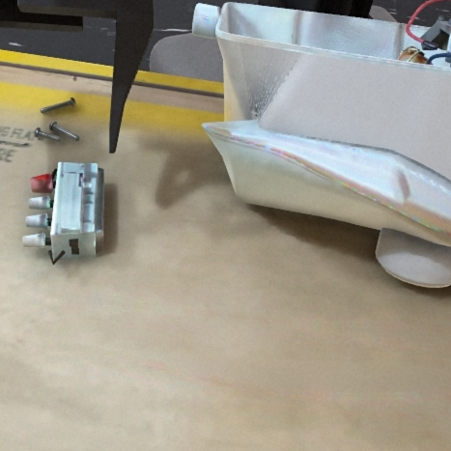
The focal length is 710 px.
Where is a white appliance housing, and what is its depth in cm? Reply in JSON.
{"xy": [444, 195], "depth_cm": 39.1}
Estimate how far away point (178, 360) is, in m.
0.404
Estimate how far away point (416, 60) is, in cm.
42.8
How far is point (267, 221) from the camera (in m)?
0.482
